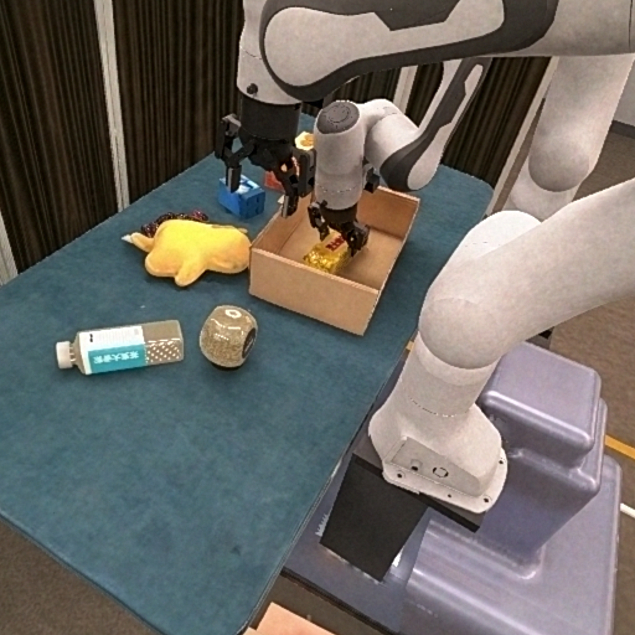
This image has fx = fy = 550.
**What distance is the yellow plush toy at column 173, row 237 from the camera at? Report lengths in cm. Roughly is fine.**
106 cm

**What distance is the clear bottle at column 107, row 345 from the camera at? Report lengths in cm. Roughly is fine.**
88 cm

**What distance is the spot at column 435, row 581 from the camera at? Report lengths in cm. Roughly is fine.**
109 cm

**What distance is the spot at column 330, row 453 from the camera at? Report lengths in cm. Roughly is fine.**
86 cm

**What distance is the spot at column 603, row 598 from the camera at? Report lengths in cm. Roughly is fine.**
114 cm

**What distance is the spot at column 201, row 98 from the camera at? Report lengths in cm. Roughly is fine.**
175 cm

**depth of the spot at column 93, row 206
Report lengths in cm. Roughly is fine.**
165 cm

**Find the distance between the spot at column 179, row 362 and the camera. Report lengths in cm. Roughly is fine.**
95 cm

